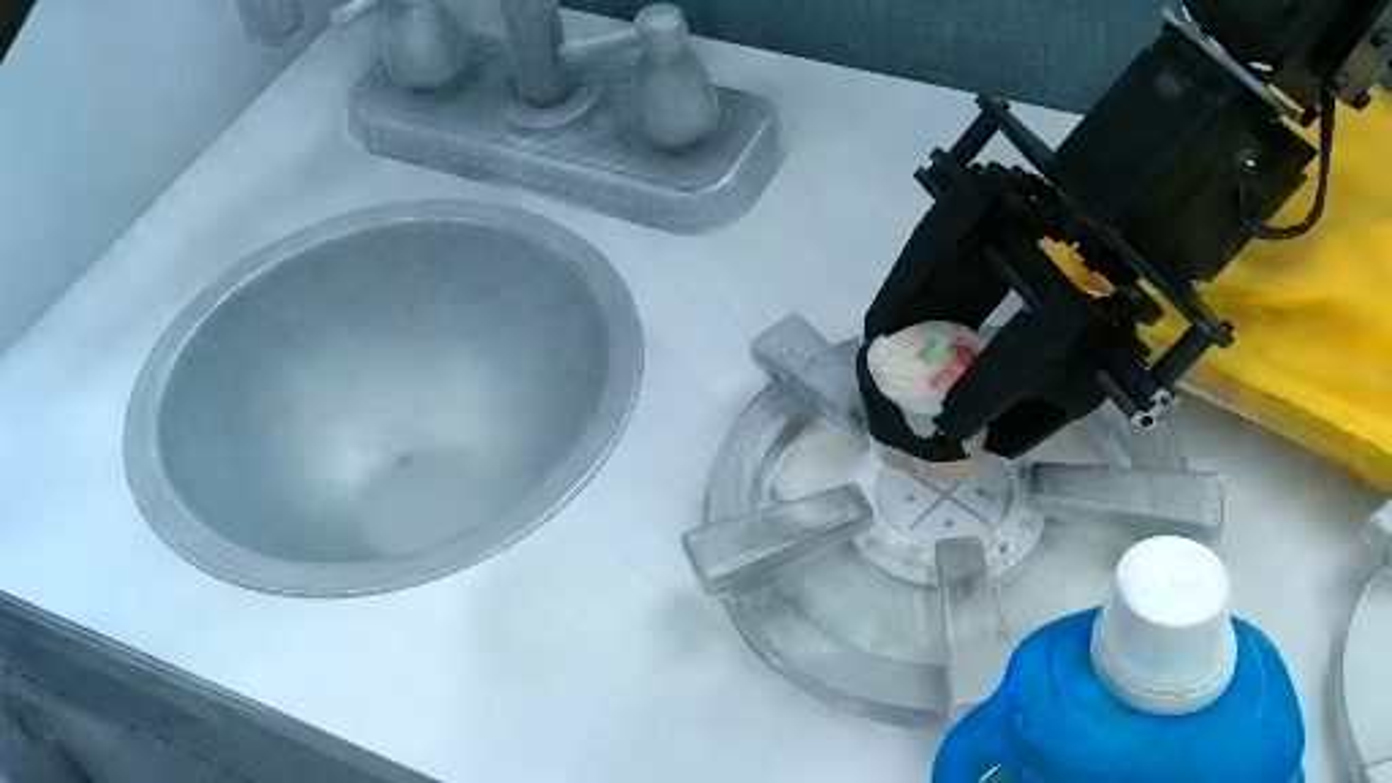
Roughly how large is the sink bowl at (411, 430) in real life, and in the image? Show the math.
Real span ~ 16.0 cm
Edge pixels: (136, 505), (630, 293)
Span in the image = sqrt((630 - 136)**2 + (505 - 293)**2) = 538 px
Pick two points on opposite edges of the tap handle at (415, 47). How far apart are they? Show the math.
Real span ~ 2.8 cm
Edge pixels: (384, 47), (466, 47)
Span in the image = 466 - 384 = 82 px
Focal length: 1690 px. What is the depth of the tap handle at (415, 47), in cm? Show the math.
Depth = focal length * real span / span in the image = 1690 * 2.8 / 82 = 57.7 cm
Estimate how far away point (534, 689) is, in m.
0.437
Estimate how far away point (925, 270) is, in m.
0.417
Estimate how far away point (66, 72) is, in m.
0.537
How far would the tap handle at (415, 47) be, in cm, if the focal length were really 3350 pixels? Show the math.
Depth = focal length * real span / span in the image = 3350 * 2.8 / 82 = 114.4 cm
